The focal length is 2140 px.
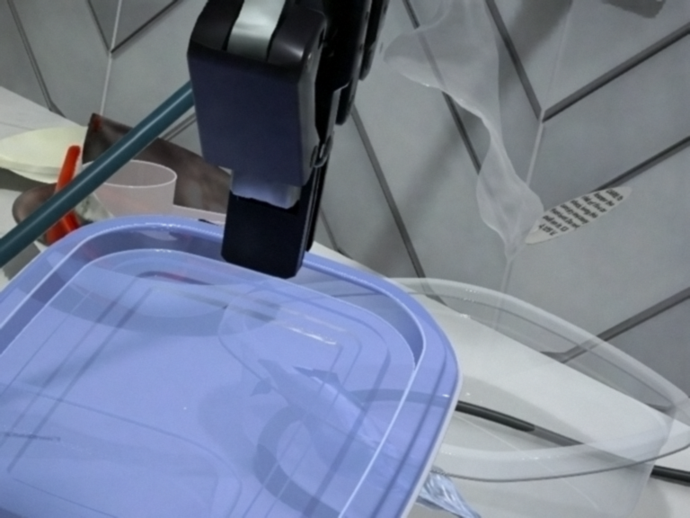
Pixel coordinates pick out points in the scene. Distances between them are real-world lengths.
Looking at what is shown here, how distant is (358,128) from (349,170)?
0.077 ft

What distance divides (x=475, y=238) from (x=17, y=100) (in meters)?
0.34

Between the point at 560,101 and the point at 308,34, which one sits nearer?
the point at 308,34

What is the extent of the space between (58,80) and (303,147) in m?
0.75

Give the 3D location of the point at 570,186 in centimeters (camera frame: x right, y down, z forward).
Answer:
(10.7, -3.4, 101.3)

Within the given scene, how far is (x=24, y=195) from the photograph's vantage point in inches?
39.54

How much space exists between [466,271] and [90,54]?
29.3 centimetres

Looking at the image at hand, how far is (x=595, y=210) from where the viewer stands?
97.2 centimetres

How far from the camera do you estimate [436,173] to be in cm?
106.6

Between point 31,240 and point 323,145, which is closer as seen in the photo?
point 323,145

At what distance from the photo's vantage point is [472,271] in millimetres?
1058

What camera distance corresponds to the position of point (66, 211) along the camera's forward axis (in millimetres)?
794

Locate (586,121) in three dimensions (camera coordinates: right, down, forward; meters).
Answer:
(0.113, -0.064, 1.002)

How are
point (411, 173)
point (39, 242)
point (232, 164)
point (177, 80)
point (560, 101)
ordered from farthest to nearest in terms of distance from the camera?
point (177, 80) > point (411, 173) > point (560, 101) > point (39, 242) > point (232, 164)

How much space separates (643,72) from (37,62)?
0.42 meters

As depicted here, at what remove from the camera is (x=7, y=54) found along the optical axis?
1.28m

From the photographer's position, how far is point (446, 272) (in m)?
1.07

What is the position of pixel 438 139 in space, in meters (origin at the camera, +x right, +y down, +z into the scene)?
(0.047, -0.059, 1.063)

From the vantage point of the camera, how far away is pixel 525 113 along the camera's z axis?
1.03m

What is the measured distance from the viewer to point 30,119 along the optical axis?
4.040ft

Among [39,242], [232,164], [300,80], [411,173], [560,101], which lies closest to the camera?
[300,80]

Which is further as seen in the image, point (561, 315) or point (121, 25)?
point (121, 25)

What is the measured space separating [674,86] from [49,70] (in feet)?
1.41
